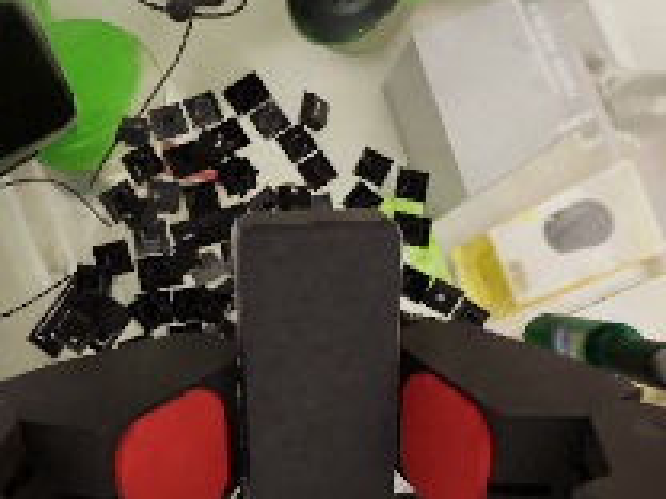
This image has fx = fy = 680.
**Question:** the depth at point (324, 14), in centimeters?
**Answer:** Roughly 37.8 cm.

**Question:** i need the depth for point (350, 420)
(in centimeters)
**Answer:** Roughly 16.5 cm.

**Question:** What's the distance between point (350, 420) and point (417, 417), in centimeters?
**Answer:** Roughly 1.6 cm.

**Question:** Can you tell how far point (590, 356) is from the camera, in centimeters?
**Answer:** Roughly 29.9 cm.

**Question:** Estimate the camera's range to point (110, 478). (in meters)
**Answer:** Roughly 0.137 m.

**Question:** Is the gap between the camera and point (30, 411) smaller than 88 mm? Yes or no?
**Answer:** No.

